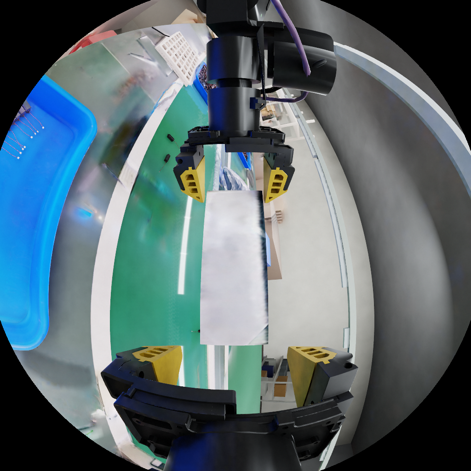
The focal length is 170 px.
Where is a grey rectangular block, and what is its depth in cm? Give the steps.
Pixel: (227, 226)
Edge pixels: (201, 267), (267, 267)
Apparent size = 267 - 201 = 66 px
Physical size ~ 7.8 cm
Distance = focal length * physical size / apparent size = 170 * 7.8 / 66 = 20.1 cm
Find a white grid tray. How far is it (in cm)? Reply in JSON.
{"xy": [183, 64], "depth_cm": 46.4}
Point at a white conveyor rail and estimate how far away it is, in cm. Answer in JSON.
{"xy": [122, 184], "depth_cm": 28.4}
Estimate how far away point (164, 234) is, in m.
0.408
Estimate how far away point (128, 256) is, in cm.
29.5
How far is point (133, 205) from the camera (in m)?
0.319
